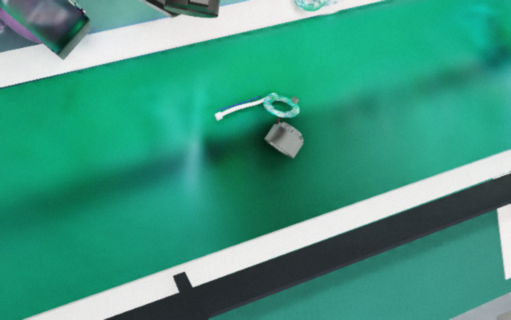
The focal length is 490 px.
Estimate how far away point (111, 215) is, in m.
0.74
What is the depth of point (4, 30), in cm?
65.5
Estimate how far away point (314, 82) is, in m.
0.81
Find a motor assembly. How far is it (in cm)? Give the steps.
Pixel: (279, 136)
Endpoints: (282, 96), (284, 153)
Apparent span = sqrt((284 - 282)**2 + (153 - 96)**2) = 57 px
Actual span ~ 9.3 cm
Depth = focal length * actual span / apparent span = 490 * 9.3 / 57 = 79.9 cm
